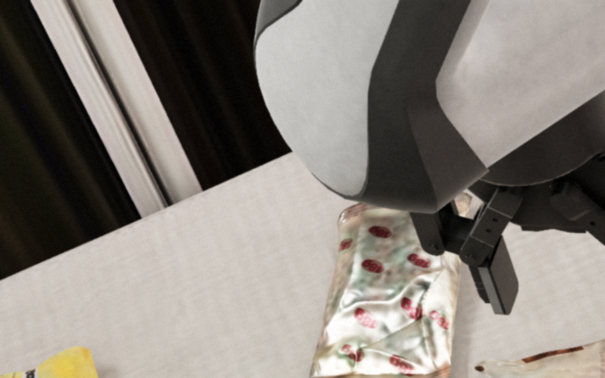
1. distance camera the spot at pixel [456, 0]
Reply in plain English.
Approximately 502 millimeters.
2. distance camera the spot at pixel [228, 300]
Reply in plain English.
Approximately 1156 millimeters.
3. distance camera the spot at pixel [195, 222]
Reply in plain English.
Approximately 1225 millimeters.
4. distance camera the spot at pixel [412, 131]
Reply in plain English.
Approximately 565 millimeters.
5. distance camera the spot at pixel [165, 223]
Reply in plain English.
Approximately 1235 millimeters.
